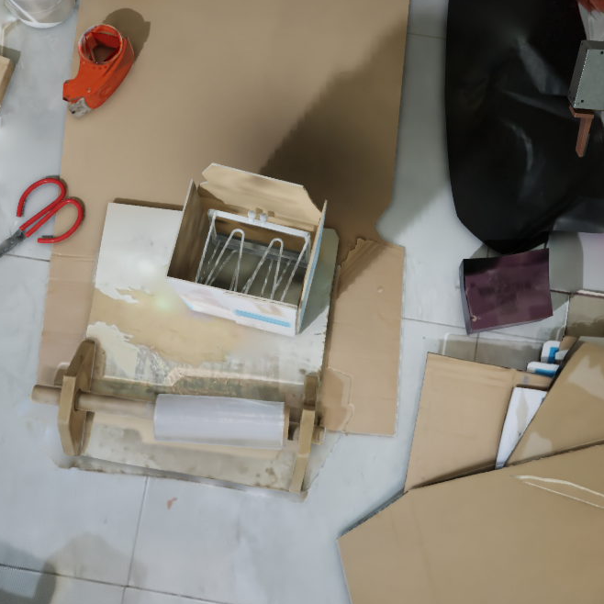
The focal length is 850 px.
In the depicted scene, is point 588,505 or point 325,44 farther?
point 325,44

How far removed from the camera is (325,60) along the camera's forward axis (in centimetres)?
153.1

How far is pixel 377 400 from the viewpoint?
1.438 m

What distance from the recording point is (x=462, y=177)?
4.876ft

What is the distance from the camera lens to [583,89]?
118.7 centimetres

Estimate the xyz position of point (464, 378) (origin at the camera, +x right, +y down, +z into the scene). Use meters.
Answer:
(0.263, 0.125, 1.390)

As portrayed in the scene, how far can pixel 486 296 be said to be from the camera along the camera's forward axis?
1.388 m

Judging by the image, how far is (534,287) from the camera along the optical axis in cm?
138.5

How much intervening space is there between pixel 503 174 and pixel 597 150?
175 mm

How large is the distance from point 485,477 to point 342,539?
0.252m

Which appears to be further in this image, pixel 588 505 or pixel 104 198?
pixel 104 198

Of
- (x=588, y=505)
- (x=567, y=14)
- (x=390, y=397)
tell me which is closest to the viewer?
(x=588, y=505)

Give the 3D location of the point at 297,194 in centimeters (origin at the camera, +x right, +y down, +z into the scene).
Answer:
(-0.6, -14.1, 111.4)

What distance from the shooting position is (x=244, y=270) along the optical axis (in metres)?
1.449

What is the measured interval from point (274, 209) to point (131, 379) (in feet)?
1.352

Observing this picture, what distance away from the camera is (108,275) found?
144.7 cm

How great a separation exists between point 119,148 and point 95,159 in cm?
4.8

